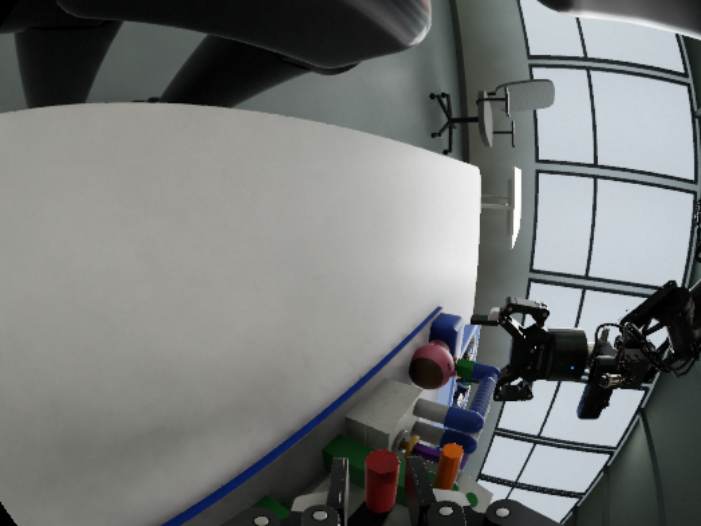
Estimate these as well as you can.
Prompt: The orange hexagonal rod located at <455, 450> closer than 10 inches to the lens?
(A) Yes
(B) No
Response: A

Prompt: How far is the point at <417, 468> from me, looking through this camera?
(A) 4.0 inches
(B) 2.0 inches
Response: A

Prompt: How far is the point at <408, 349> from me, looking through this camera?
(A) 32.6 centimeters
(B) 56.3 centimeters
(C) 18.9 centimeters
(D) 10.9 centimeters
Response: A

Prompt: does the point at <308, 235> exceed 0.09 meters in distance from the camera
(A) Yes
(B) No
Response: A

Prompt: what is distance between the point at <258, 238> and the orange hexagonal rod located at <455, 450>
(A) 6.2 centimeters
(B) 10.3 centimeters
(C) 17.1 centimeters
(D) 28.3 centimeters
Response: C

